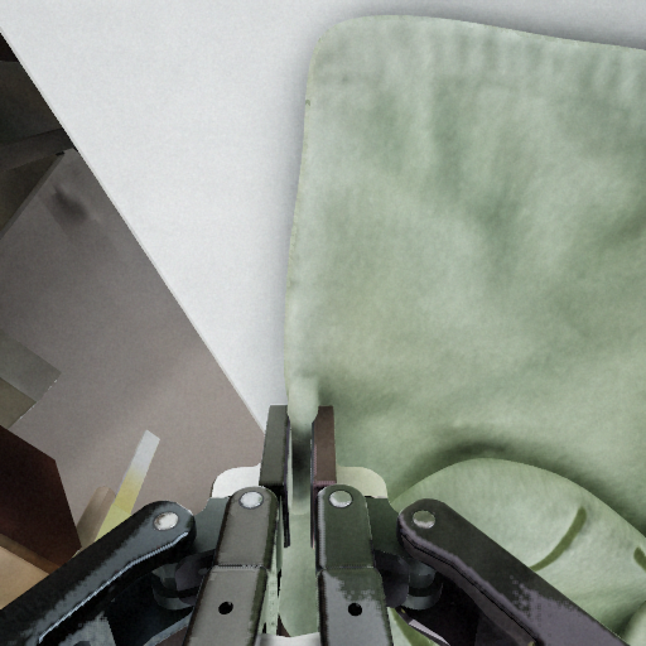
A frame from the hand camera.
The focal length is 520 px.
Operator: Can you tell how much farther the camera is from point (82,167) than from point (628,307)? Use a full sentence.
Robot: Behind point (628,307), at a greater camera distance, sits point (82,167), by 71.5 cm.
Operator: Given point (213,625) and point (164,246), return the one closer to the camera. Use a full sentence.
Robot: Weighing point (213,625) against point (164,246) for camera distance, the nearer is point (213,625).
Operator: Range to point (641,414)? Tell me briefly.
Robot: The camera depth at point (641,414) is 16.5 cm.
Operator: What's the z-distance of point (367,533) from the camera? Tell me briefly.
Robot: The camera is separated from point (367,533) by 11.1 cm.
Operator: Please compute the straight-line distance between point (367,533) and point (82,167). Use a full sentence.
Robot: Measured point to point, point (367,533) and point (82,167) are 91.7 cm apart.
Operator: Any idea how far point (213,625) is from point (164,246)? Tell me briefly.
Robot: The distance separating point (213,625) and point (164,246) is roughly 10.5 cm.
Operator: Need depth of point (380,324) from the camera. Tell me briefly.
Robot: Measured from the camera, point (380,324) is 15.4 cm away.
